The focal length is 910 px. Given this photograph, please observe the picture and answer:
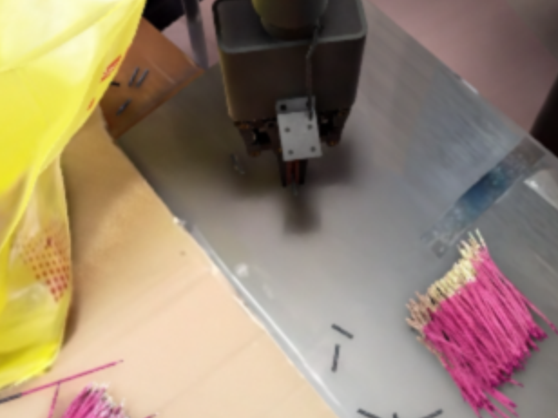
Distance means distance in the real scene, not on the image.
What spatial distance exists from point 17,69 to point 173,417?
305mm

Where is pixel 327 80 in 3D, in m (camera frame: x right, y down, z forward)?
(0.033, -0.088, 0.621)

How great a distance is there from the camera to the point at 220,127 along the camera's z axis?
816 millimetres

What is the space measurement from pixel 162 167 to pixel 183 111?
0.190ft

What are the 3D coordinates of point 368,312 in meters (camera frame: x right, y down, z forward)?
(0.074, 0.085, 0.745)

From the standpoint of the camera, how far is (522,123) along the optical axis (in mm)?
1667

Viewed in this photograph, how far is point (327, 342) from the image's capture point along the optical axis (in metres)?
0.736

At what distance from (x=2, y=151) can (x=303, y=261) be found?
0.285 m

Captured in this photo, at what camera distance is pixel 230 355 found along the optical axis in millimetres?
729

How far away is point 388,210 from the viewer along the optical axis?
782 millimetres

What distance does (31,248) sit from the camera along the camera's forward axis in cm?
70.5

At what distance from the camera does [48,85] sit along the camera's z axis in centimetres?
53.7

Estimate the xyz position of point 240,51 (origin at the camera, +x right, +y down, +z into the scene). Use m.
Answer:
(-0.024, -0.099, 0.574)

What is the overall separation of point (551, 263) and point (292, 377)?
24.1 cm

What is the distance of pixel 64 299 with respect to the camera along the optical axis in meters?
0.723

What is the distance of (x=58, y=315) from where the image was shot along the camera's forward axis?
28.47 inches
